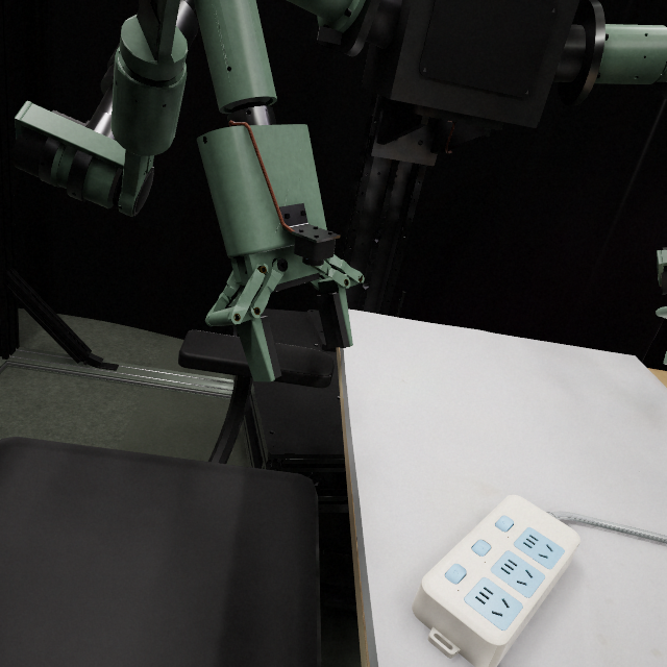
camera to point column 594, row 187 distance pls
1.745 metres
i need the depth for point column 304, row 212
0.477 metres
Depth comparison between point column 450, row 19 and the white power strip at column 482, row 572: which is farther?
Point column 450, row 19
Point column 263, row 242 closer than 0.3 metres to the lens? (Y/N)
N
i need the depth for point column 63, row 47
1.638 metres
Camera distance of point column 163, row 191?
1.835 metres
What distance separates point column 72, row 641 from the camera?
0.578 metres
Distance from point column 304, row 212 to the white power strip at column 482, row 572?
0.311 metres
